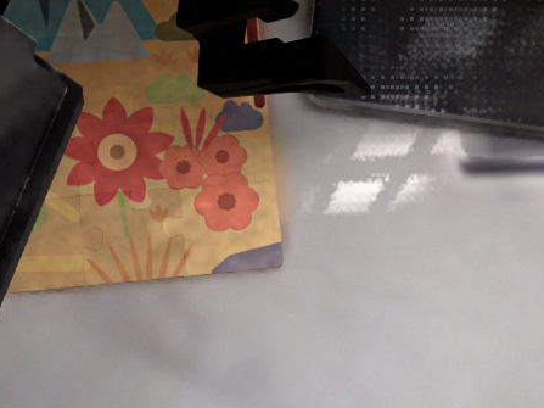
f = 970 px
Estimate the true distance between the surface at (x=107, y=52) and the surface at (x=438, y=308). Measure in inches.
That's roughly 9.0 in.

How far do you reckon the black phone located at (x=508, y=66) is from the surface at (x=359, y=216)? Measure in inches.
Looks like 4.8 in.

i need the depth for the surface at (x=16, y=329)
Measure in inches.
Its depth is about 19.9 in.

